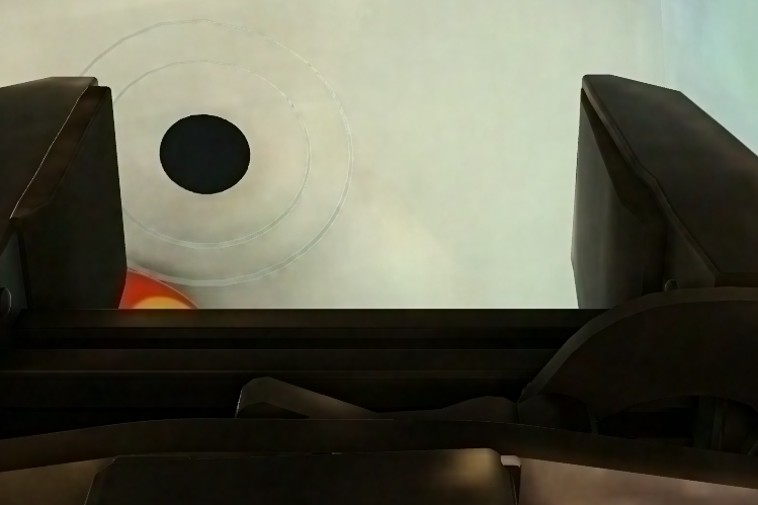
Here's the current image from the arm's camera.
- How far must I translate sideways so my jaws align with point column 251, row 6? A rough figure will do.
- left: 2cm
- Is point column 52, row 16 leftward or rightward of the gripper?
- left
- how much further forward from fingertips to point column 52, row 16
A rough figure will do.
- around 9cm
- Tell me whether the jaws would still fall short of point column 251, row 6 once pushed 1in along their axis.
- yes
